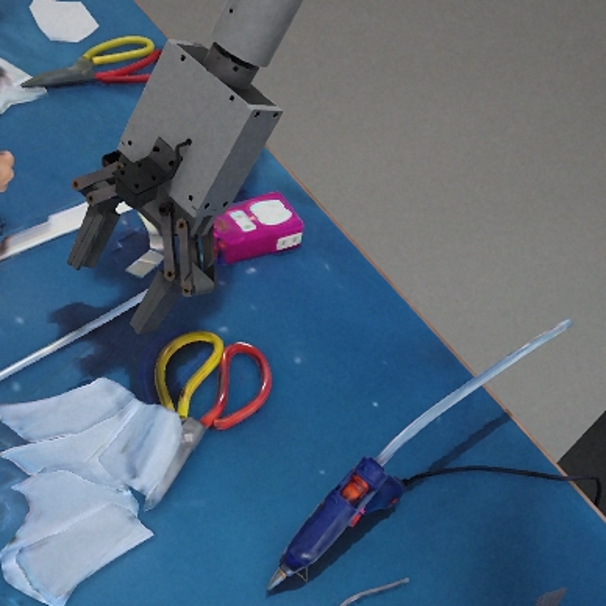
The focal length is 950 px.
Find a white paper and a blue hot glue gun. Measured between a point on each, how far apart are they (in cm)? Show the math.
White paper: pixel (52, 24), depth ≈ 124.7 cm
Blue hot glue gun: pixel (317, 531), depth ≈ 70.2 cm
Difference in the image plane ≈ 63.8 cm
Depth difference = 124.7 − 70.2 = 54.5 cm
Straight-line distance = √(difference in the image plane² + depth difference²) = √(63.8² + 54.5²) = 83.9 cm
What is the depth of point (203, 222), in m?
0.723
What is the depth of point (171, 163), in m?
0.693
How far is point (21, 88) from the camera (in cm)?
113.9
